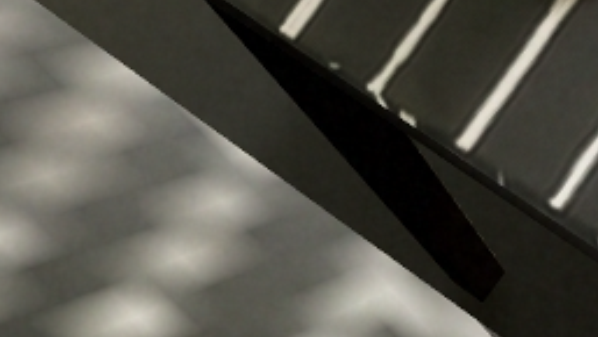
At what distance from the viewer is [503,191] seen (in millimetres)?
473

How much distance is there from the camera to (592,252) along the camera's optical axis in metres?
0.459

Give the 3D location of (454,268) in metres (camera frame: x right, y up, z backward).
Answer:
(0.124, -0.080, -1.086)

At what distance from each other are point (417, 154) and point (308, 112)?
0.401 feet

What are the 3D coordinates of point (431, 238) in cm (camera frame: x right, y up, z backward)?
(9.8, -5.1, -100.7)

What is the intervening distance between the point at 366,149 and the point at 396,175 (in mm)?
64

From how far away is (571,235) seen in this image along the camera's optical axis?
45.9 cm

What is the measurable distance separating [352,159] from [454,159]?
1.262 feet

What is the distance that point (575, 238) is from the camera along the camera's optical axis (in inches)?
17.97

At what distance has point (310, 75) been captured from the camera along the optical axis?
73.1cm

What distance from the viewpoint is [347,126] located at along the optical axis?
79.9cm

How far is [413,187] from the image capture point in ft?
3.036

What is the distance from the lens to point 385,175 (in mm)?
879

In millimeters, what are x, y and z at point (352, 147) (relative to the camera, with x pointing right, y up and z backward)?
(32, 13, -820)

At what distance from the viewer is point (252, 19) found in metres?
0.519
